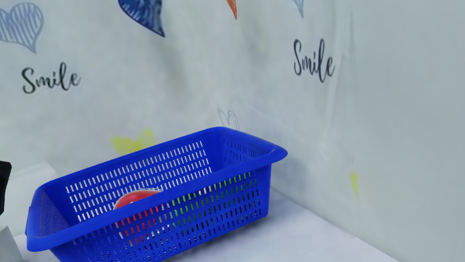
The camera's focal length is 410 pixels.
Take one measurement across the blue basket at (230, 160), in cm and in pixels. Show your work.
Real size ≈ 32.7 cm
Edge pixels: (34, 251), (280, 146)
Size in the image = √((280 − 34)² + (251 − 146)²) = 267 px
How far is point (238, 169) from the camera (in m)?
0.527
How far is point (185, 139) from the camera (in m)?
0.740
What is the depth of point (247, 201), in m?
0.572
